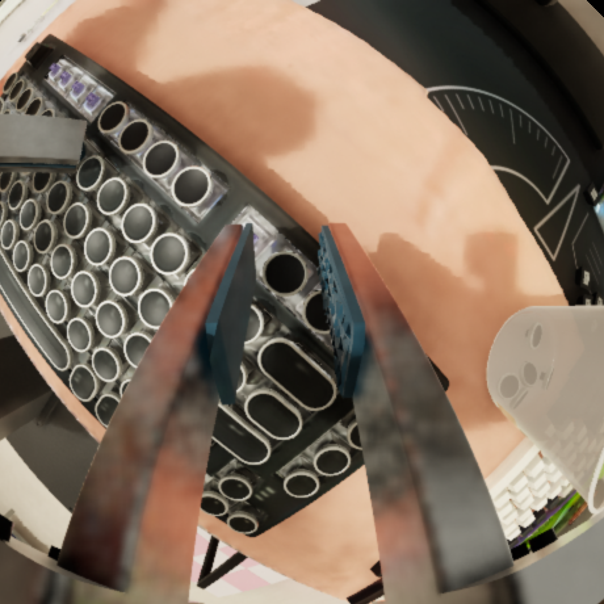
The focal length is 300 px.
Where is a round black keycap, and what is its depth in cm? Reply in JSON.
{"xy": [277, 272], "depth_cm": 10.4}
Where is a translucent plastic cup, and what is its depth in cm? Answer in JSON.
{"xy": [595, 394], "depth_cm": 6.2}
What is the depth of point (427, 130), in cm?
12.8
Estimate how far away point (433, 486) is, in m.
0.023
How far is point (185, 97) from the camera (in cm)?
12.3
